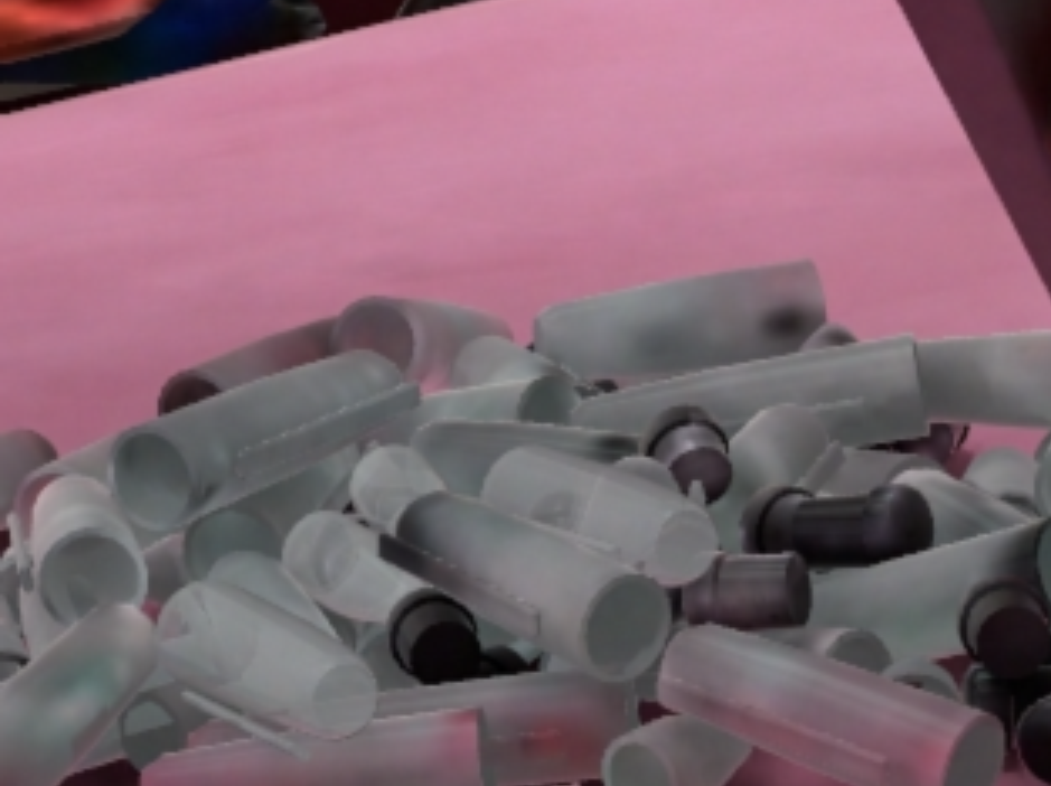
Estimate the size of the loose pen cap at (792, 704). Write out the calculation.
True size ≈ 3.3 cm
Edges: (665, 658), (996, 778)
Size in the image = √((996 - 665)² + (778 - 658)²) = 352 px
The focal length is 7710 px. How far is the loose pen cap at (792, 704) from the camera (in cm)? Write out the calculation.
Distance = focal length × true size / size in the image = 7710 × 3.3 / 352 = 72.3 cm
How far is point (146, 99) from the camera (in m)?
1.081
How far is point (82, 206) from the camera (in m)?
1.014
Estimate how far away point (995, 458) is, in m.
0.789
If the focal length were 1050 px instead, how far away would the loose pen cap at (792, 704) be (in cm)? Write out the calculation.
Distance = focal length × true size / size in the image = 1050 × 3.3 / 352 = 9.8 cm
